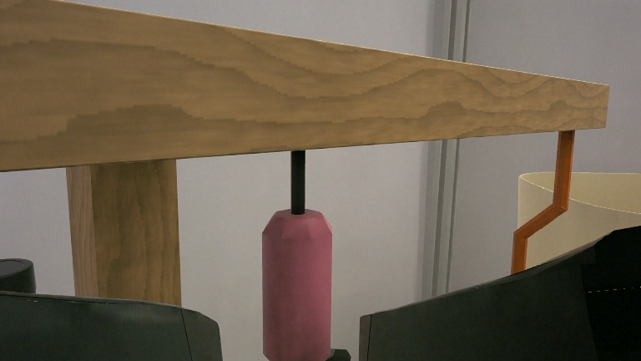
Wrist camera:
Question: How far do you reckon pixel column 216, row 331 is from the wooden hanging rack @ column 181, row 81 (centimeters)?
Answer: About 4.3 centimeters

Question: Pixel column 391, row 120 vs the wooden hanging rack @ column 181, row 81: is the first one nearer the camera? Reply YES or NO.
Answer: NO

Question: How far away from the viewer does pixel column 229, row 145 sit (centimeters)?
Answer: About 5.9 centimeters

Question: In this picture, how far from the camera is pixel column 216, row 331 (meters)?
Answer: About 0.077 meters

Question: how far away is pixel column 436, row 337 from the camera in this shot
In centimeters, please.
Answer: About 3.1 centimeters

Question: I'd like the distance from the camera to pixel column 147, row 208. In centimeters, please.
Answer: About 13.1 centimeters

